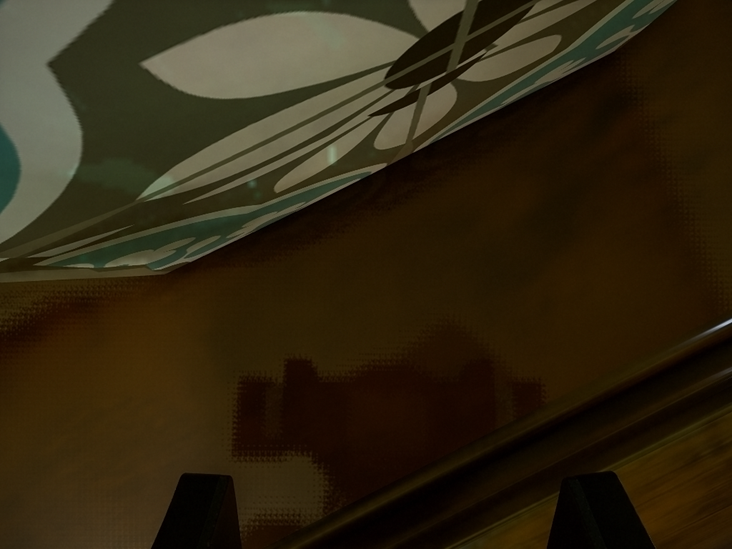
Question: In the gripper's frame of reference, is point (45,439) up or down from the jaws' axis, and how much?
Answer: It's 1.6 centimeters down in the gripper's frame.

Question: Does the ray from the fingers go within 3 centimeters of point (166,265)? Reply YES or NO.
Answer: NO

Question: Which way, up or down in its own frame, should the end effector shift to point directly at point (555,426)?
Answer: Shift down.

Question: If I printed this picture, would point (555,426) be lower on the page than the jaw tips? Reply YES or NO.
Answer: NO.

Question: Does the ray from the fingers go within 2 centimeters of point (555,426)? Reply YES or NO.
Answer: NO

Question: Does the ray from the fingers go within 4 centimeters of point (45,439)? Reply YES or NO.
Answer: NO

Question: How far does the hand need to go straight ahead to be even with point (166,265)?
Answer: Still 3.5 centimeters.

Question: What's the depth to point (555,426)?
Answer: 12.2 centimeters, roughly.

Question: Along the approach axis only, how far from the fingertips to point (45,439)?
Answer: Still 3.2 centimeters.

